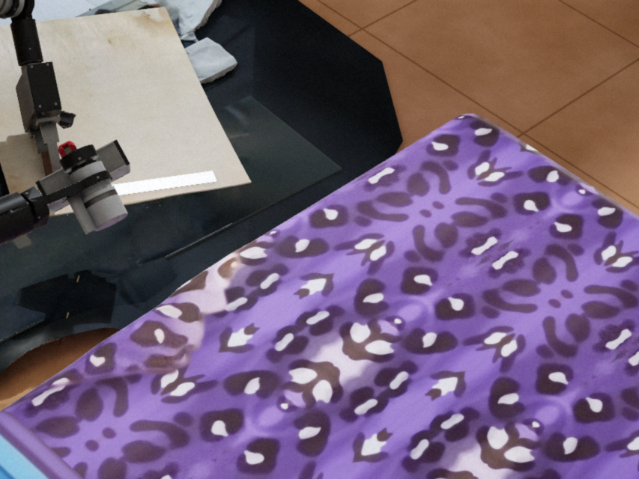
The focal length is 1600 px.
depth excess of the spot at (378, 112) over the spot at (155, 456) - 2.8ft
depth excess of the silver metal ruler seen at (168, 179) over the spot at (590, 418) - 1.5ft
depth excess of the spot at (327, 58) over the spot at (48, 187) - 2.1ft
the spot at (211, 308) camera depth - 7.8ft
